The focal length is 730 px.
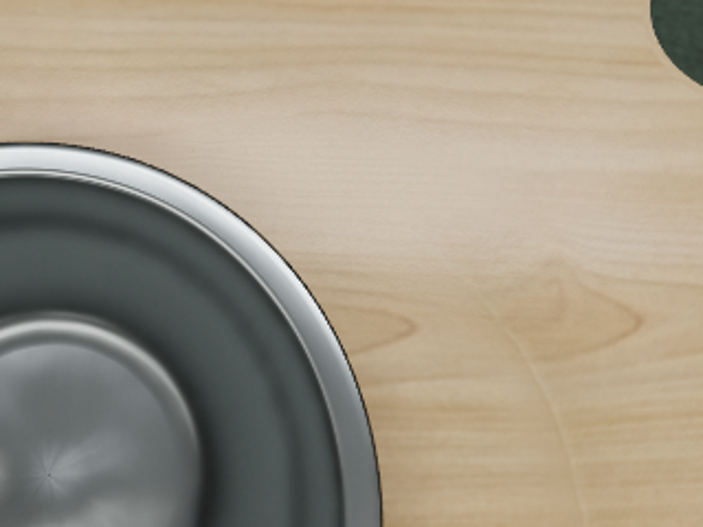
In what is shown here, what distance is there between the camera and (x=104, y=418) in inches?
6.91

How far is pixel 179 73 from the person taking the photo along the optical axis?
0.667 ft

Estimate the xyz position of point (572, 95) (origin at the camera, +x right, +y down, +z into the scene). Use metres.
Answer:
(0.060, -0.051, 0.230)

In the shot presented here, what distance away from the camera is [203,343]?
0.559 feet

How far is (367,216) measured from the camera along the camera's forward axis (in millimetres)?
208

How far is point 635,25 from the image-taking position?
9.42 inches

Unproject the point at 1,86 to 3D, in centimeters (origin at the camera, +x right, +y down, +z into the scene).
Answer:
(-10.3, -5.1, 19.0)

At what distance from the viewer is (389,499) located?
0.195m

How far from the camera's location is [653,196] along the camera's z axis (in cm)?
22.9

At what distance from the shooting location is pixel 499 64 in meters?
0.227

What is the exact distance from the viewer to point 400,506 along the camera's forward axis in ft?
0.642

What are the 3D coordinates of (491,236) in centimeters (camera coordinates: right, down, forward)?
(3.4, -0.9, 21.5)
